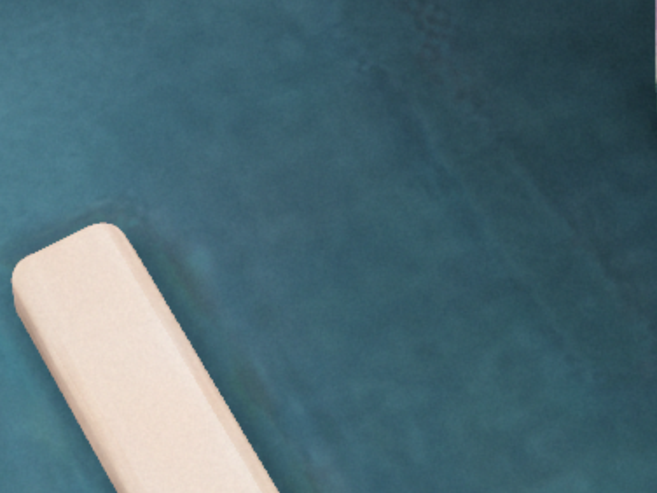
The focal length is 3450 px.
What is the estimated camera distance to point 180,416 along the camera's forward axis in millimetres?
1105

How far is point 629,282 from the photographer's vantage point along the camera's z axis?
1129 millimetres

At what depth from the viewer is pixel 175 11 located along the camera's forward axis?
48.40 inches

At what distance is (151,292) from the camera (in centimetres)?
113.7

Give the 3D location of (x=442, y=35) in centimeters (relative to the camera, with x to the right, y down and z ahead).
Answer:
(4.0, -7.3, 120.4)

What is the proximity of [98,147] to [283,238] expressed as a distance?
0.08 m

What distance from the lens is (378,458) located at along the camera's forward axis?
1.10 meters

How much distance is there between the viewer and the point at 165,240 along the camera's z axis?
1.17 metres

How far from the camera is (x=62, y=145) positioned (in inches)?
47.28

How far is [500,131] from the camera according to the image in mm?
1174

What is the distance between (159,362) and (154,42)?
151mm

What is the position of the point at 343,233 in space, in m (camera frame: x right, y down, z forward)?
(0.005, -0.004, 1.159)
